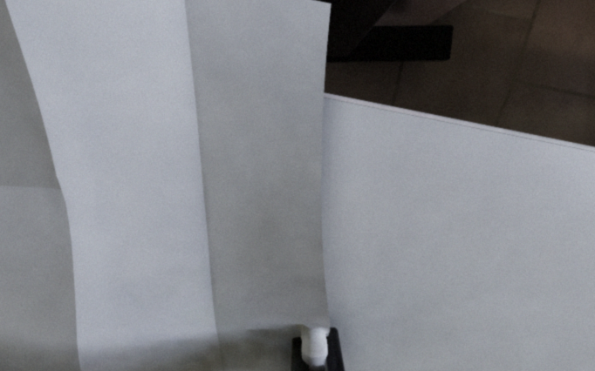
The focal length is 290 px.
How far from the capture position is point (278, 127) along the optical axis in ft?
0.300

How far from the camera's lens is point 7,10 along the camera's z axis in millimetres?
80

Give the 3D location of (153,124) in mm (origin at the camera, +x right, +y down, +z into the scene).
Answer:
(-48, -21, 97)

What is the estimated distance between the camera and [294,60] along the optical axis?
87 mm

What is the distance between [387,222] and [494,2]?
953 mm

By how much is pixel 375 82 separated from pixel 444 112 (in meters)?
0.223

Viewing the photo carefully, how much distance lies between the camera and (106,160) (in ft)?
0.319

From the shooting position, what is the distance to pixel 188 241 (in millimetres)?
107

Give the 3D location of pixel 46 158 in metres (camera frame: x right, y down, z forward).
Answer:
(-0.082, -0.009, 0.094)

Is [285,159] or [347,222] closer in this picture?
[285,159]

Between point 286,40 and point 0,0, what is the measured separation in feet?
0.260

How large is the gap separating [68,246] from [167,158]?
4.6cm

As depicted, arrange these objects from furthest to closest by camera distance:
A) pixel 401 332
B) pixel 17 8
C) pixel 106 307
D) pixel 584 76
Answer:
pixel 584 76, pixel 401 332, pixel 106 307, pixel 17 8

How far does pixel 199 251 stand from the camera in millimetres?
108

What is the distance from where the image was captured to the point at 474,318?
0.423ft

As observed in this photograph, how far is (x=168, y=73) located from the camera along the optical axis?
0.308ft

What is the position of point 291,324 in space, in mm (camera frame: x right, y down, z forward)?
(-2, 51, 105)

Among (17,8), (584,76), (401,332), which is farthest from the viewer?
(584,76)

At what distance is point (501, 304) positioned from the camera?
0.127 metres

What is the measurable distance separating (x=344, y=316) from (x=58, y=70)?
0.139 meters

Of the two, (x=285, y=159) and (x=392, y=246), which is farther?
(x=392, y=246)

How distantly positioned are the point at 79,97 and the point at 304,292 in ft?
0.315

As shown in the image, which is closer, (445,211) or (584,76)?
(445,211)
